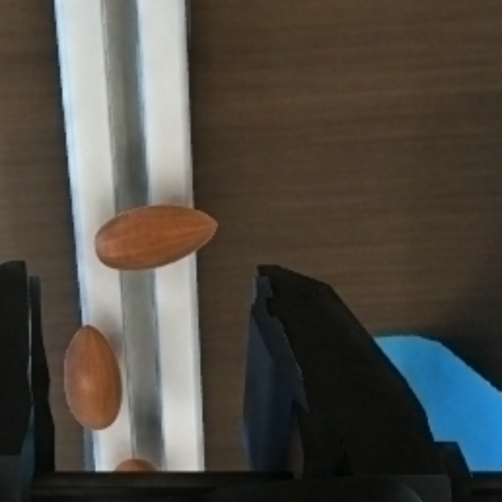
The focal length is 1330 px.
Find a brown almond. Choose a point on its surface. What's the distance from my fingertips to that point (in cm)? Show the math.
Where the fingertips would meet: pixel (143, 340), depth ≈ 19.1 cm
Brown almond: pixel (143, 246), depth ≈ 21.1 cm
Forward = object depth − fingertip depth = 21.1 − 19.1 = 2.0 cm
Right of the fingertips ≈ 0.1 cm
Down from the fingertips ≈ -1.3 cm
Distance = √(forward² + right² + down²) = √(2.0² + 0.1² + (-1.3)²) = 2.4 cm
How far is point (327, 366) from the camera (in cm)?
16.5
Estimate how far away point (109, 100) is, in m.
0.213
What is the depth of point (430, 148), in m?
0.235
